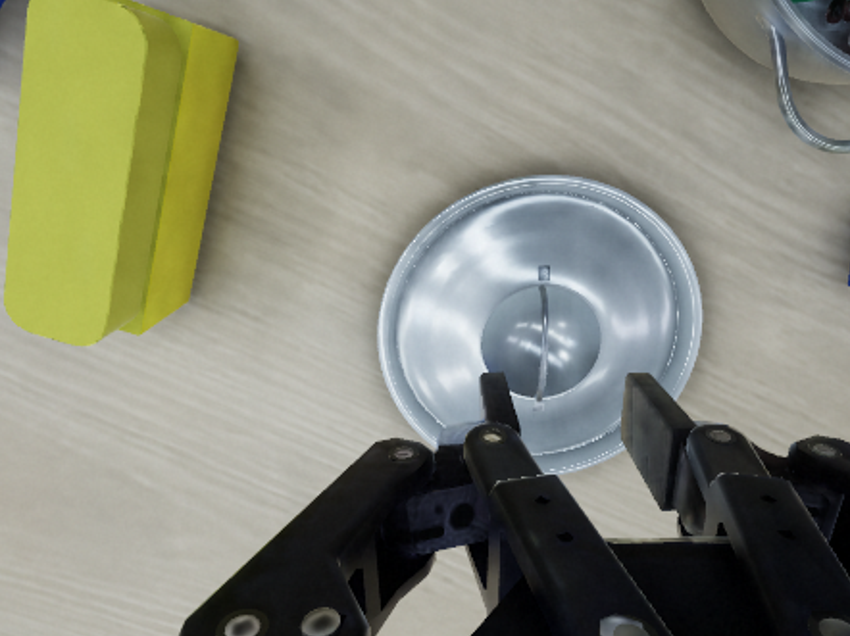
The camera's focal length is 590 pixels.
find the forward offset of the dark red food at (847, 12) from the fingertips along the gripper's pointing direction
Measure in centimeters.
5.5 cm
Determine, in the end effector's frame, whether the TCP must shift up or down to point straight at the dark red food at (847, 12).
Up
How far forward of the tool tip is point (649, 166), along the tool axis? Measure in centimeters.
6.2 cm
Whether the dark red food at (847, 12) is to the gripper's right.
Yes
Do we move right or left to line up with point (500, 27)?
Left
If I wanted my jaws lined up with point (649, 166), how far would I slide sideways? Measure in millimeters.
39 mm right
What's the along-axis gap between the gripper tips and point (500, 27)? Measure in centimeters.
6.2 cm
